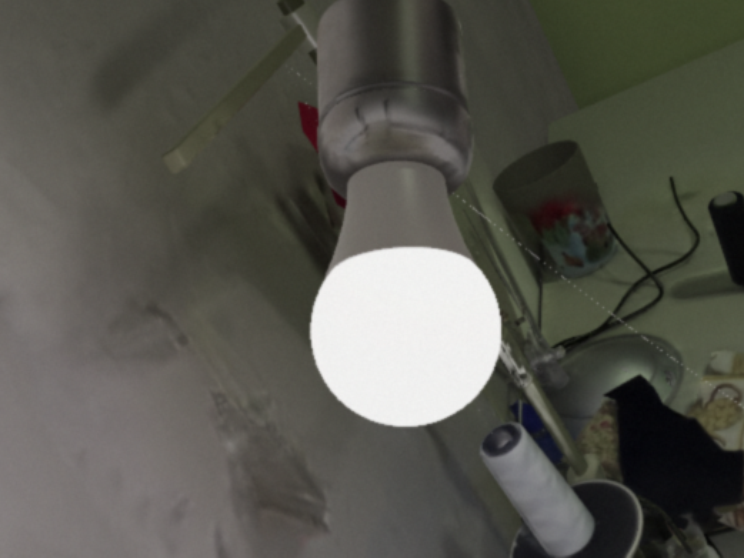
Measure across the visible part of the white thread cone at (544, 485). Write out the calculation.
Actual span ≈ 4.6 cm
Opposite edges: (515, 507), (561, 473)
Span in pixels = sqrt((561 - 515)^2 + (507 - 473)^2) = 57 px
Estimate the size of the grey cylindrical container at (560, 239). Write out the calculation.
Actual span ≈ 21.6 cm
Opposite edges: (528, 152), (587, 270)
Span in pixels = sqrt((587 - 528)^2 + (270 - 152)^2) = 132 px
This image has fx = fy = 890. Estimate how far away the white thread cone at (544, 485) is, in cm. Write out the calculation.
Depth = focal length * actual span / span in pixels = 890 * 4.6 / 57 = 71.8 cm
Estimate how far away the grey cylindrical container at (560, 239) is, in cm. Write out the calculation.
Depth = focal length * actual span / span in pixels = 890 * 21.6 / 132 = 145.6 cm
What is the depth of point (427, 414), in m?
0.27
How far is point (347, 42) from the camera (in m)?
0.30
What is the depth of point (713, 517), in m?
0.88
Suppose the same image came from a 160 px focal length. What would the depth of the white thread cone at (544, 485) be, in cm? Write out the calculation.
Depth = focal length * actual span / span in pixels = 160 * 4.6 / 57 = 12.9 cm
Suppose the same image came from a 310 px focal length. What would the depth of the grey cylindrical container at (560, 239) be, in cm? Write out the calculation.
Depth = focal length * actual span / span in pixels = 310 * 21.6 / 132 = 50.7 cm
